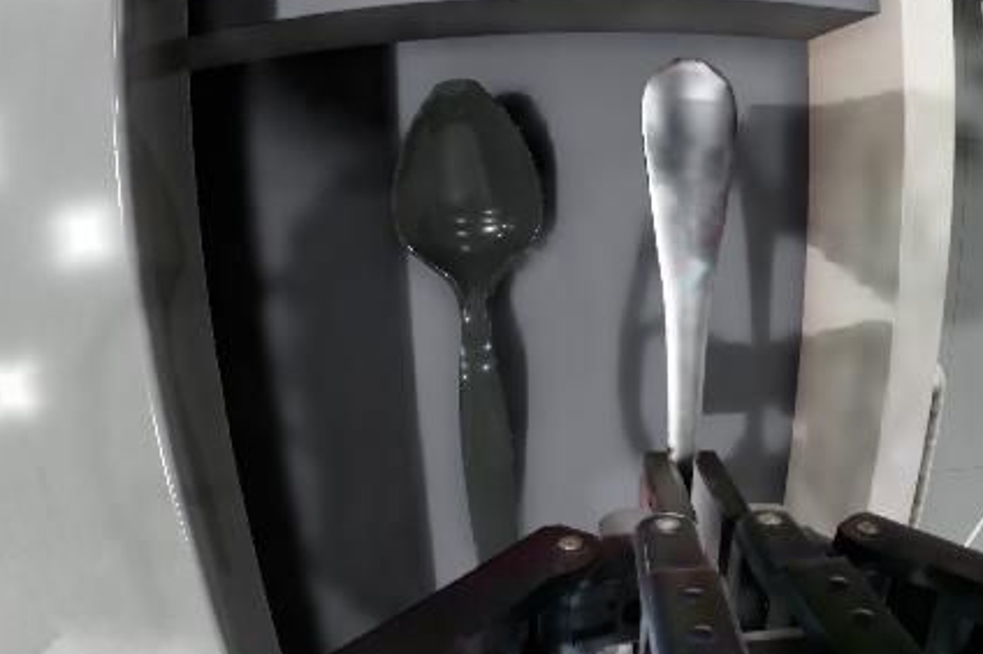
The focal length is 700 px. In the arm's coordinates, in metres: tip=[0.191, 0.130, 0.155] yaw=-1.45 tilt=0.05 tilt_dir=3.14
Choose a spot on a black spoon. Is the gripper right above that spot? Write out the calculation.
Black spoon: pixel (446, 184)
Spot straight below the gripper: (623, 345)
Gap right in the image ≈ -0.070 m
Gap up in the image ≈ 0.069 m
Image right, in the arm's axes = (cos(yaw), sin(yaw)) = (cos(-1.45), sin(-1.45)) = (0.121, -0.993)
Image up, in the arm's axes = (-sin(yaw), cos(yaw)) = (0.993, 0.121)
Move = gap right × image right + gap up × image up = -0.070 × (0.121, -0.993) + 0.069 × (0.993, 0.121) = (0.060, 0.078) m
Goal = tip + move = (0.191, 0.130) + (0.060, 0.078) = (0.251, 0.208) m
Distance to move = √(0.060² + 0.078²) = 0.098 m
Lined up (within 0.02 m)? 0.098 ≥ 0.02, so no
